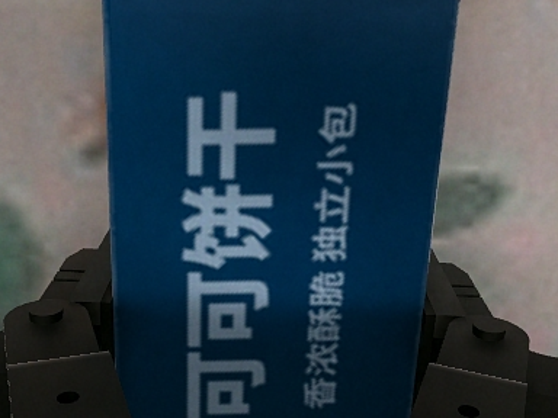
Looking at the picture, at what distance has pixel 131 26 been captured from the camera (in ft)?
0.361

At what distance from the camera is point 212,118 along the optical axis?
114mm

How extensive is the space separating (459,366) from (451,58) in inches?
1.72

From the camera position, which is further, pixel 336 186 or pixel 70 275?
pixel 70 275

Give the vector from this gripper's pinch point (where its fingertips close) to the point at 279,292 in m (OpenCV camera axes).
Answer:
(0.002, -0.002, -0.034)

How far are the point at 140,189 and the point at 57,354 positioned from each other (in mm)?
27

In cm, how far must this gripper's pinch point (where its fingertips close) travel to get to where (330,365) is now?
3.3

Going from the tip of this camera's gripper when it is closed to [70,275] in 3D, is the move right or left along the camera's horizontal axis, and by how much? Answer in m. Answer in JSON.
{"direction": "left", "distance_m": 0.035}

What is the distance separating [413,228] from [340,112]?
2.2 cm

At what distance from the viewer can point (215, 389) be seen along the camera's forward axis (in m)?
0.130

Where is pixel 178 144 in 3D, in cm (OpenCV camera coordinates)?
(-1.5, -1.0, 11.6)

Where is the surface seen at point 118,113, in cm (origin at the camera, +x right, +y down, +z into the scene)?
(-2.3, -1.4, 11.4)

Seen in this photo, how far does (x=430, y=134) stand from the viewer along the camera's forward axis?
0.379ft

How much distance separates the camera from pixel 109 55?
111 millimetres

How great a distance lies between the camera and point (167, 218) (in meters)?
0.119

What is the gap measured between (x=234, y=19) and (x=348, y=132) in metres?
0.023

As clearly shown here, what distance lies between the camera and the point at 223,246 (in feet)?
0.397

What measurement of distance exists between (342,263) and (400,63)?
32mm

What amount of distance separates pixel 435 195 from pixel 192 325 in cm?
4.4

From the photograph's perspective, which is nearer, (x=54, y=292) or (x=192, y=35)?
(x=192, y=35)

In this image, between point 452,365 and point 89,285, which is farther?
point 89,285

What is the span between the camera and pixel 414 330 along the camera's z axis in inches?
4.97

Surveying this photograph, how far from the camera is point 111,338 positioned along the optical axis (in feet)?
0.410

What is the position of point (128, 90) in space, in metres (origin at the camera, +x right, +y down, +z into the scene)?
(-0.022, -0.017, 0.113)
